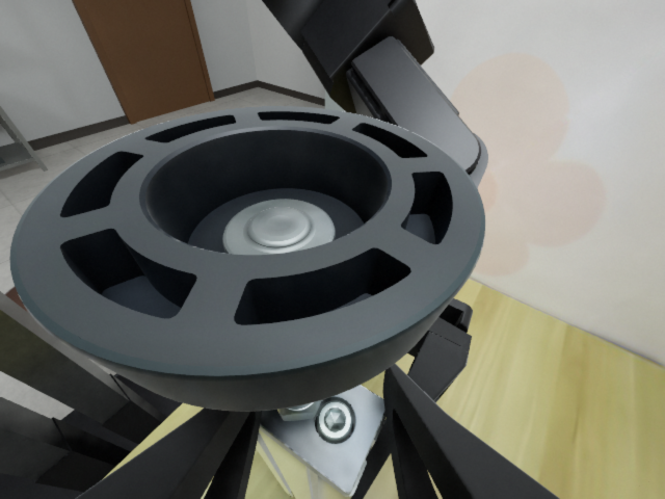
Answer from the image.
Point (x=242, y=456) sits 0.08 meters from the camera.
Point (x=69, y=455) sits 0.45 meters from the camera.
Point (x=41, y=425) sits 0.44 meters from the camera.
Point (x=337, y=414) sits 0.10 meters from the camera.
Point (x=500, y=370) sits 0.43 meters from the camera.
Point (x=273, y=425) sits 0.10 meters from the camera.
